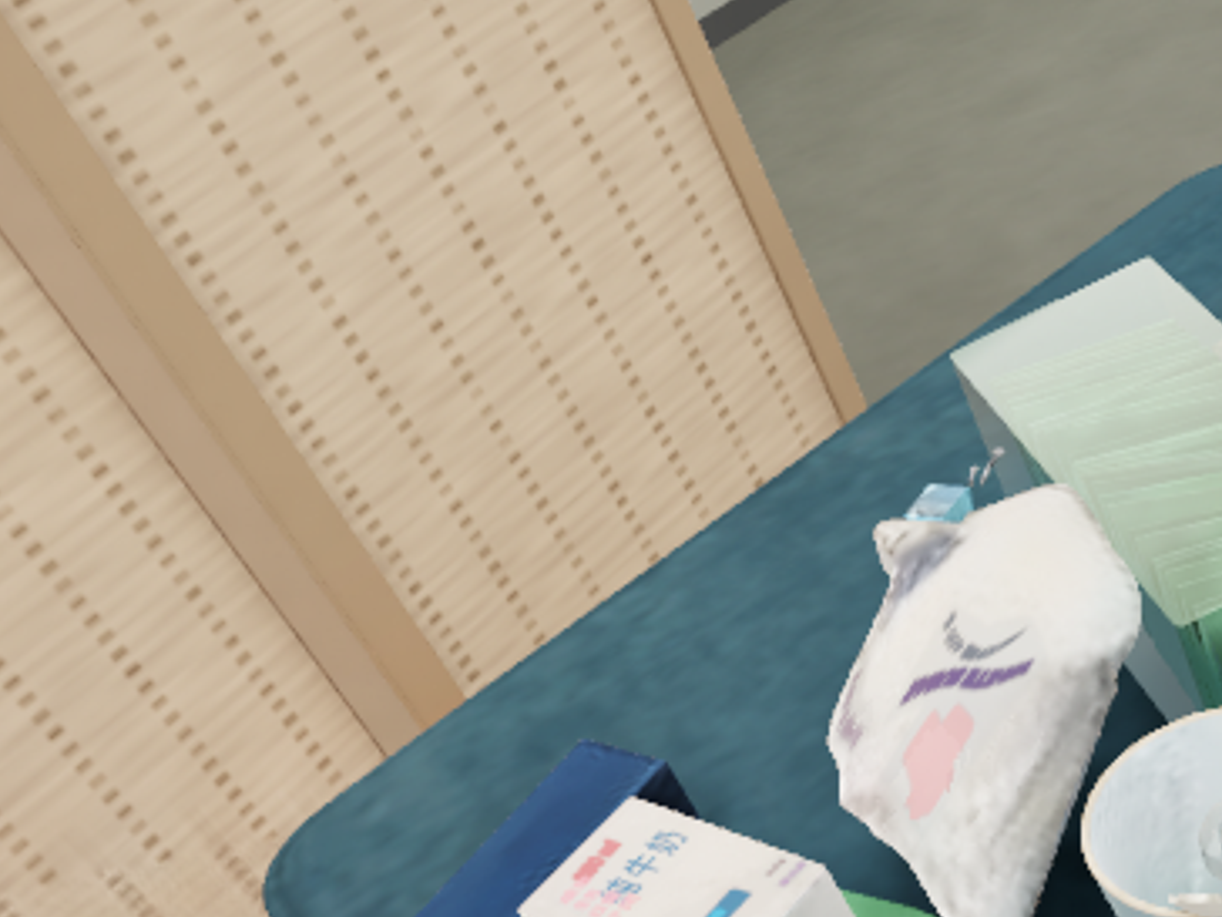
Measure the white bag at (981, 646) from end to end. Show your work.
True span ≈ 13.6 cm
Edge pixels: (905, 859), (1040, 487)
Apparent span = √((1040 - 905)² + (859 - 487)²) = 396 px
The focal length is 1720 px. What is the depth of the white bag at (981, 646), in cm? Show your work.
Distance from the camera = focal length × true span / apparent span = 1720 × 13.6 / 396 = 59.1 cm
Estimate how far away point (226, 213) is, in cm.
110.4
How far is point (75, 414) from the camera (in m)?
1.066
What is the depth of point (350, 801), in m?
0.851
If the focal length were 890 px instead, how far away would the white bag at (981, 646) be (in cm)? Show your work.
Distance from the camera = focal length × true span / apparent span = 890 × 13.6 / 396 = 30.6 cm
